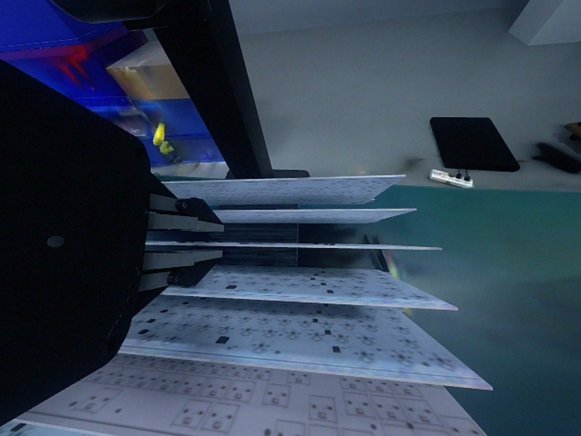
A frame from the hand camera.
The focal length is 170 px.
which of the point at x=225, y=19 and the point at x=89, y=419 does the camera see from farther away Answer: the point at x=225, y=19
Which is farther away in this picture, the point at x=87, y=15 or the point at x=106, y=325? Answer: the point at x=87, y=15
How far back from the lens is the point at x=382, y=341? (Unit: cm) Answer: 12.9 cm
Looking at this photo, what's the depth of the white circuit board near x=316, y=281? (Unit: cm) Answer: 17.0 cm
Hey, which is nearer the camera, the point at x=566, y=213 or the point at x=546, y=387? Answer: the point at x=546, y=387
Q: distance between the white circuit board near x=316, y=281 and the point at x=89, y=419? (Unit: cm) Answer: 17.3 cm
